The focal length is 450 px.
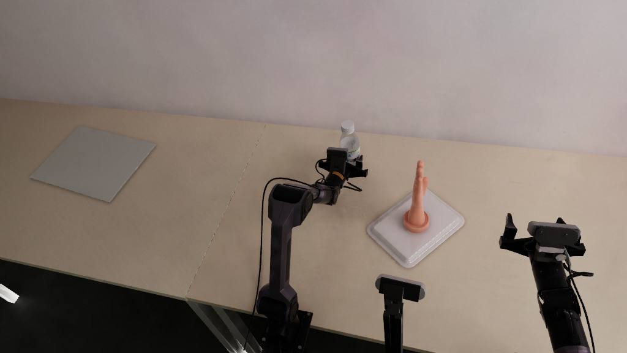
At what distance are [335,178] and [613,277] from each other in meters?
0.802

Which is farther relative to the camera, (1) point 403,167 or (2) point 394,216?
(1) point 403,167

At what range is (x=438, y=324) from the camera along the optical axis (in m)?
1.208

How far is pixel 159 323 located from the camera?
214.3 centimetres

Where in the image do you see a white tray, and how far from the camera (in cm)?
(417, 246), 134.2 cm

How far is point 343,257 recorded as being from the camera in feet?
4.518

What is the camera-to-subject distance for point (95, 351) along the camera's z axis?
2101mm

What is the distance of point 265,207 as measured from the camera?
5.051 ft

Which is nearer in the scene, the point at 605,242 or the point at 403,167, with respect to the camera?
the point at 605,242

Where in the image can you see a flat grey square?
[88, 168]

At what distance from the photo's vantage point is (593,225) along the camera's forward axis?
1.324 metres

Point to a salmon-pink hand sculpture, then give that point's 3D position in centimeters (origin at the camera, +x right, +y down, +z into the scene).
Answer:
(416, 221), at (30.7, 13.4, 134.9)

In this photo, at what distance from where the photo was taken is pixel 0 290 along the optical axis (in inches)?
88.39

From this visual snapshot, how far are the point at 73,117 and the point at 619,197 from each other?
6.944 feet

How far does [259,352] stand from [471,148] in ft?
3.775

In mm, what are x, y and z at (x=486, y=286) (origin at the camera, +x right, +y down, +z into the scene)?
(479, 304, 1255)

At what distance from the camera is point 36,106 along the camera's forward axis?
6.898ft

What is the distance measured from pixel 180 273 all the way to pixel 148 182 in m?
0.435

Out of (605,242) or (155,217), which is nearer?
(605,242)

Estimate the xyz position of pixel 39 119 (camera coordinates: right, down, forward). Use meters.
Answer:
(-1.231, -0.257, 2.036)
